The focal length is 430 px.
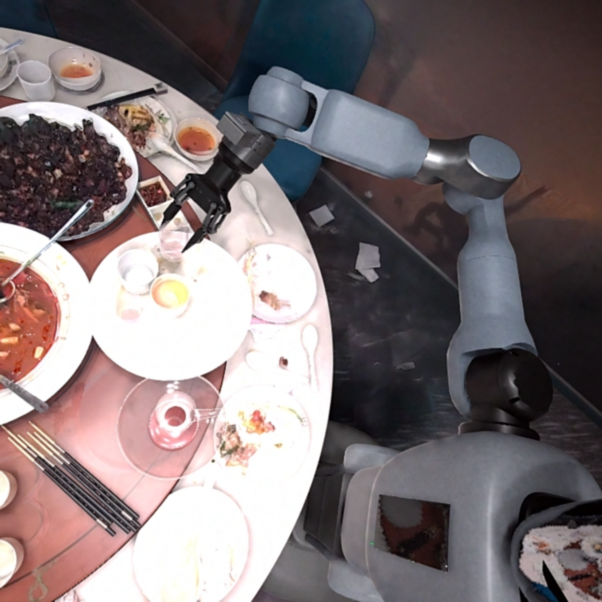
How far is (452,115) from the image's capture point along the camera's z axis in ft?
5.12

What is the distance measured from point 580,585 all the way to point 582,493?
0.23 m

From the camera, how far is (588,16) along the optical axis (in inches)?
45.12

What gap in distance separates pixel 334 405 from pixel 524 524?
1.42 metres

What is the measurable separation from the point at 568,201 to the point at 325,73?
0.99 metres

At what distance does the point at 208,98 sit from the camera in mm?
2194

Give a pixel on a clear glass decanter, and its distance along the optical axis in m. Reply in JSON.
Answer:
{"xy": [161, 418], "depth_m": 0.662}

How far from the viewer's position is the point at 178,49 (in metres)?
2.21

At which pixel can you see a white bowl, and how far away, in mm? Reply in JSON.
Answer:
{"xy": [85, 74], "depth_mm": 1128}

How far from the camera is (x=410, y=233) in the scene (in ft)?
6.86

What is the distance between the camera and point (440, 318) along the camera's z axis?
213.2 centimetres

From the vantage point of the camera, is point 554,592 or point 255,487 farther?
point 255,487

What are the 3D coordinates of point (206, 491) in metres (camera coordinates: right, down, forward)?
(-0.185, 0.373, 0.851)

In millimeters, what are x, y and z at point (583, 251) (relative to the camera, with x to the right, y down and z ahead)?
(1045, -184, 1602)

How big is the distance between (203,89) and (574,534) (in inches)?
92.75

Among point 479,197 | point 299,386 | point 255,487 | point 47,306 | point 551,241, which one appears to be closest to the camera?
point 479,197

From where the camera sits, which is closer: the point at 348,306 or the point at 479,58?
the point at 479,58

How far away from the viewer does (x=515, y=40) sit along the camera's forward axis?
1.28 metres

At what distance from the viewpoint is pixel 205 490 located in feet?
2.79
